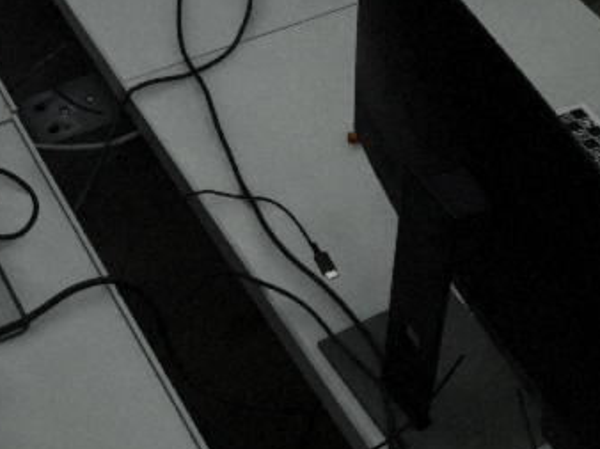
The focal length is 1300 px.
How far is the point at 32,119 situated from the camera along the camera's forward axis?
1.80 m

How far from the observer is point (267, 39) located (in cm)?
186.1

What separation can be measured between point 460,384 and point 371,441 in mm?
126

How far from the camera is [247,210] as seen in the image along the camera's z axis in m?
1.65

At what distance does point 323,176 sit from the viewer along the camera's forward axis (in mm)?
1695

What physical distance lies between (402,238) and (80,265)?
0.47 meters

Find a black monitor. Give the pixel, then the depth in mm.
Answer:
(542,267), 1150 mm

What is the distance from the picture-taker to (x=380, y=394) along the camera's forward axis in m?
1.48

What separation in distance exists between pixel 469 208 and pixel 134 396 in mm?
478

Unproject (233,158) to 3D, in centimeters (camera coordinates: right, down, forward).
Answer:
(-8.6, -8.5, 169.0)

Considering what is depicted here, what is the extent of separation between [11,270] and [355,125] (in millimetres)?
450

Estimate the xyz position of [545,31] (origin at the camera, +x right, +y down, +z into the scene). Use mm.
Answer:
(352, -279, 1908)

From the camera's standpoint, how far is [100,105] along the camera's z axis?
1.82 meters

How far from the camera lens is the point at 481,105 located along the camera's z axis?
1.18 metres

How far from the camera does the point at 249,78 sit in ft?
5.93
